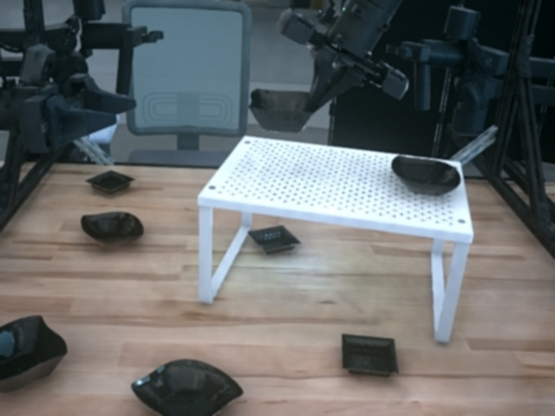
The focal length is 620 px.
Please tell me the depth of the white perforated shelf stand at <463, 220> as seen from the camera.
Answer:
718 millimetres
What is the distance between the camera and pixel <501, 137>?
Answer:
1190 millimetres
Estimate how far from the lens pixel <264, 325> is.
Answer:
775 millimetres
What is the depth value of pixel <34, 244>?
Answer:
919 millimetres
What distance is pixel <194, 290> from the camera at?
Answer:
835 millimetres
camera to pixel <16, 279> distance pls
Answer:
835 millimetres
